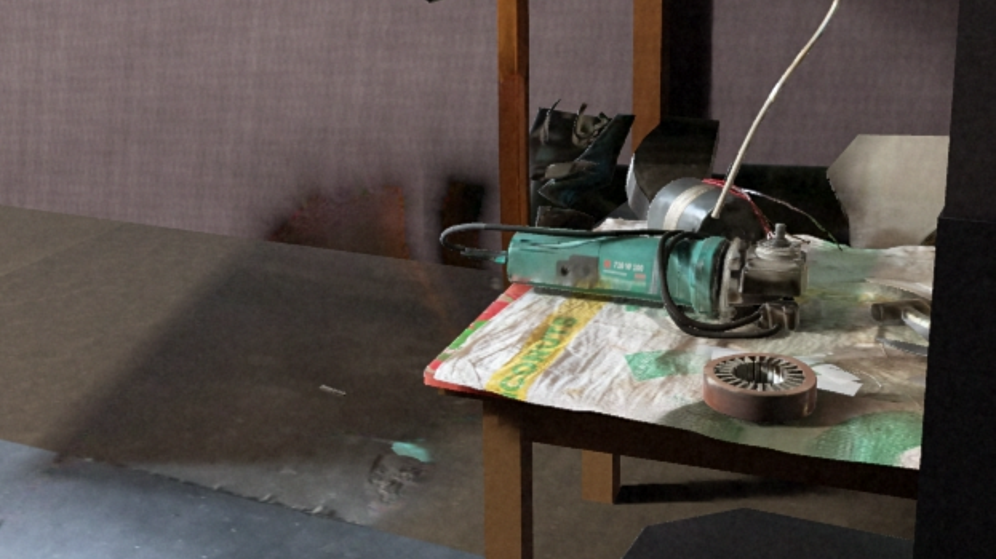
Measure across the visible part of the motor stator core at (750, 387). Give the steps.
Actual size ≈ 9.1 cm
Endpoints: (701, 387), (816, 387)
Size in the image = 816 − 701 = 115 px
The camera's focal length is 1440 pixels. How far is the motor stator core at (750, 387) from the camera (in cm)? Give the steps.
Depth = focal length × actual size / size in the image = 1440 × 9.1 / 115 = 113.9 cm
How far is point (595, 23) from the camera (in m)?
2.288
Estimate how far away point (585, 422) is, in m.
1.298
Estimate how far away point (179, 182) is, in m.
2.781
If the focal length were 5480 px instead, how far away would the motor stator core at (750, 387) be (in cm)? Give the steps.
Depth = focal length × actual size / size in the image = 5480 × 9.1 / 115 = 433.6 cm
